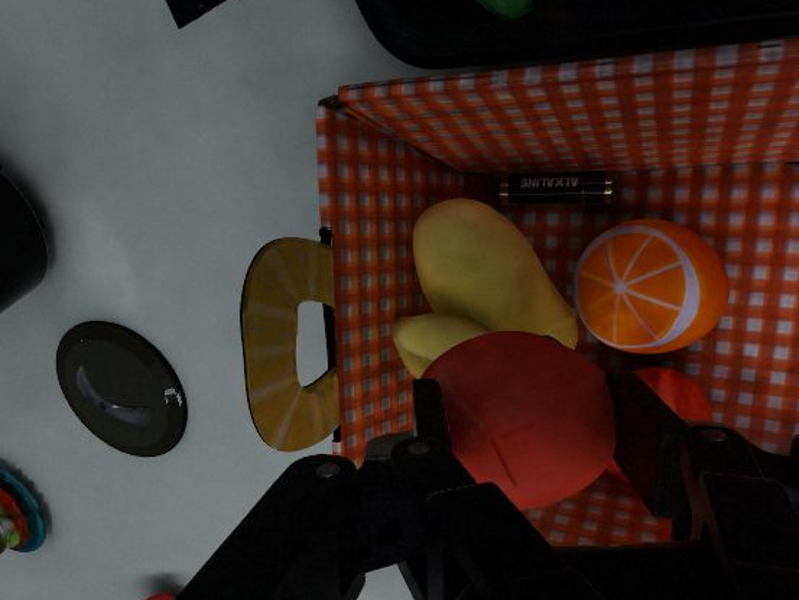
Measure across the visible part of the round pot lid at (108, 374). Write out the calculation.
Real span ≈ 11.0 cm
Edges: (66, 332), (177, 443)
Apparent span = √((177 − 66)² + (443 − 332)²) = 157 px
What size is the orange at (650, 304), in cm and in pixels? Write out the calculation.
Real span ≈ 5.3 cm
Edges: (650, 218), (650, 354)
Apparent span = 354 − 218 = 136 px
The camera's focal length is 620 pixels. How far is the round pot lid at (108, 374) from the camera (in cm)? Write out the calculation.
Distance = focal length × real span / apparent span = 620 × 11.0 / 157 = 43.4 cm
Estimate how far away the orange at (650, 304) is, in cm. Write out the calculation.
Distance = focal length × real span / apparent span = 620 × 5.3 / 136 = 24.2 cm
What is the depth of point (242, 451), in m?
0.438
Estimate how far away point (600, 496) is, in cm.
26.3
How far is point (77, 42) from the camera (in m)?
0.347
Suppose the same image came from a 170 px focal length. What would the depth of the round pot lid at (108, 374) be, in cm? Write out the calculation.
Distance = focal length × real span / apparent span = 170 × 11.0 / 157 = 11.9 cm
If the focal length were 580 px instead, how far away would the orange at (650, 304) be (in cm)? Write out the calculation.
Distance = focal length × real span / apparent span = 580 × 5.3 / 136 = 22.6 cm
